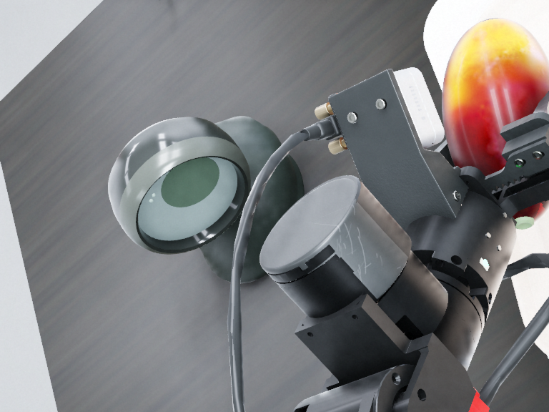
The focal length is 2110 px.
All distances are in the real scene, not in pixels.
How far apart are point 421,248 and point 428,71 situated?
0.423 meters

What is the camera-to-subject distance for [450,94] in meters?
1.163

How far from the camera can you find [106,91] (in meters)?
1.730

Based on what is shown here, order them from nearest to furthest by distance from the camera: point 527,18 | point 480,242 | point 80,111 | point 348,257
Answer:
1. point 348,257
2. point 480,242
3. point 527,18
4. point 80,111

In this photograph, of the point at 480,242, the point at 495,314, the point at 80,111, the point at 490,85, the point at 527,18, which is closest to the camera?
the point at 480,242

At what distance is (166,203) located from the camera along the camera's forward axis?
4.762 ft

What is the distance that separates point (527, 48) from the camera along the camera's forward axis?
1.160 m

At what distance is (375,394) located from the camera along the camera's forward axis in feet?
3.198

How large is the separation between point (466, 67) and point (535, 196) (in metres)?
0.107

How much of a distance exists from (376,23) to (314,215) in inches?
20.32

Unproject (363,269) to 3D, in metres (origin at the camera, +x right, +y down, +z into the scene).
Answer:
(0.042, 0.030, 1.003)

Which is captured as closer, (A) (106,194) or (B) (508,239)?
(B) (508,239)

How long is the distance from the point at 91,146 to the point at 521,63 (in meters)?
0.642

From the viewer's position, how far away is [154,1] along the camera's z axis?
1.713m

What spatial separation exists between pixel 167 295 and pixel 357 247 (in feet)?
2.057

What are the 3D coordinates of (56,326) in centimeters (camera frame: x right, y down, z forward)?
(-17.7, 9.7, 170.4)

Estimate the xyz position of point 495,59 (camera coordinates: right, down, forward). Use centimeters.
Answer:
(12.1, -8.0, 115.3)

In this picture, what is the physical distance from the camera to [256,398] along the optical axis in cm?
151.6

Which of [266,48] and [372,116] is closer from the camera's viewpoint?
[372,116]

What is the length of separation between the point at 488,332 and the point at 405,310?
371 mm

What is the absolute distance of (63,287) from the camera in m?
1.710

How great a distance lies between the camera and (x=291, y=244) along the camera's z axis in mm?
1017

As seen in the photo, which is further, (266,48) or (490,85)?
(266,48)
